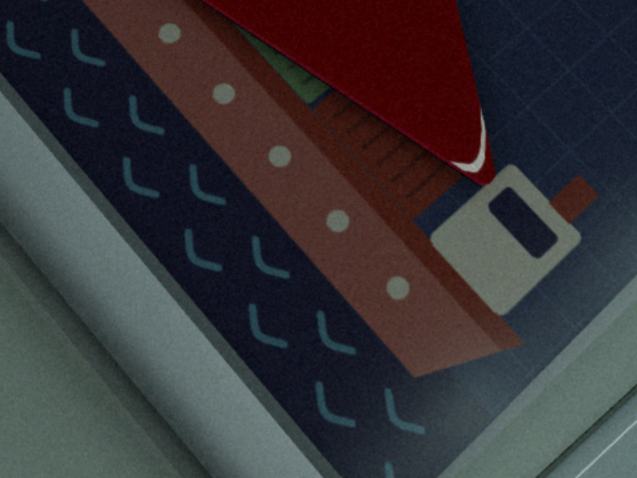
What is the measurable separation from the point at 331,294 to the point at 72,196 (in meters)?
0.033

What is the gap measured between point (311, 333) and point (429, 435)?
18mm

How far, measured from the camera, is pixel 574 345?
0.340 feet

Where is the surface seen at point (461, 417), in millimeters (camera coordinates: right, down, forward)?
(17, 21, 78)

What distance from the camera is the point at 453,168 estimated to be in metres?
0.084

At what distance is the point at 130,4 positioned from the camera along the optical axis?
9.0cm

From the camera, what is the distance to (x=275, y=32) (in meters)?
0.086

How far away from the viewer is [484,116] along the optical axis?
0.085 metres

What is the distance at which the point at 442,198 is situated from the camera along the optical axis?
8.3 centimetres

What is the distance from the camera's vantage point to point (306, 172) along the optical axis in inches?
3.33

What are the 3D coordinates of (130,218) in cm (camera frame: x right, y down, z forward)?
(-2.2, -0.3, 8.4)

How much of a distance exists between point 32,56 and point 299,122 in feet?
0.114

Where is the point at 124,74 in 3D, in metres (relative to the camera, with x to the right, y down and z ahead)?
(-0.024, -0.021, 0.088)

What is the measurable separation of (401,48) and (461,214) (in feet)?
0.074

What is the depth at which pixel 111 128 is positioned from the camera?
3.42 inches

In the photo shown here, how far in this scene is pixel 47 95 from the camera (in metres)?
0.088

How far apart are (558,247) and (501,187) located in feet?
0.034
